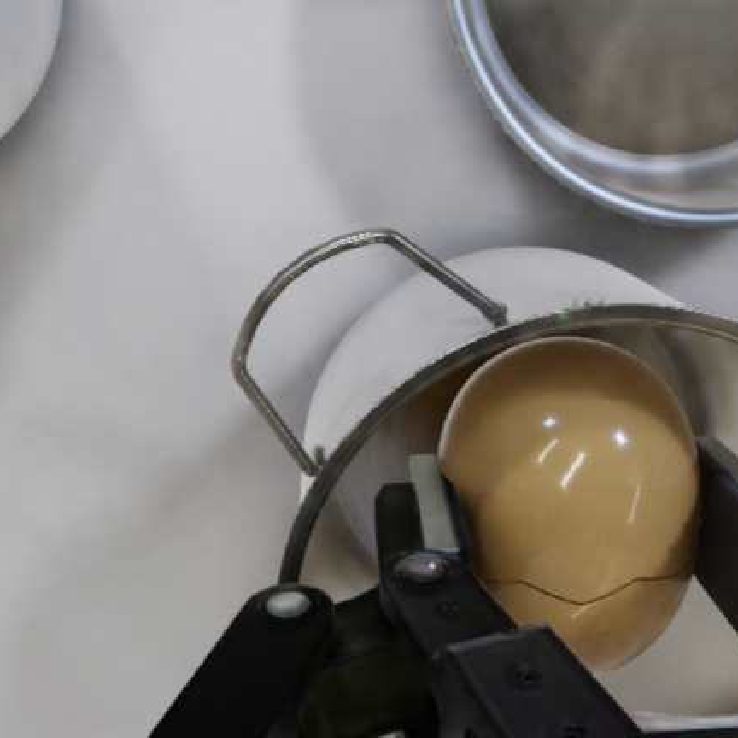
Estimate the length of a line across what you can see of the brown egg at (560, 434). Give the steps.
Physical size ≈ 4.2 cm
Edges: (531, 340), (610, 592)
Apparent size = √((610 - 531)² + (592 - 340)²) = 264 px
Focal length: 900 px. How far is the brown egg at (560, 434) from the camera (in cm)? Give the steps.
Distance from the camera = focal length × physical size / apparent size = 900 × 4.2 / 264 = 14.3 cm
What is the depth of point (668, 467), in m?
0.14
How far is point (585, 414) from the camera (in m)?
0.14
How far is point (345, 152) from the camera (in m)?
0.18
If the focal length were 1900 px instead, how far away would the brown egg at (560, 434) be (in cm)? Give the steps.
Distance from the camera = focal length × physical size / apparent size = 1900 × 4.2 / 264 = 30.2 cm
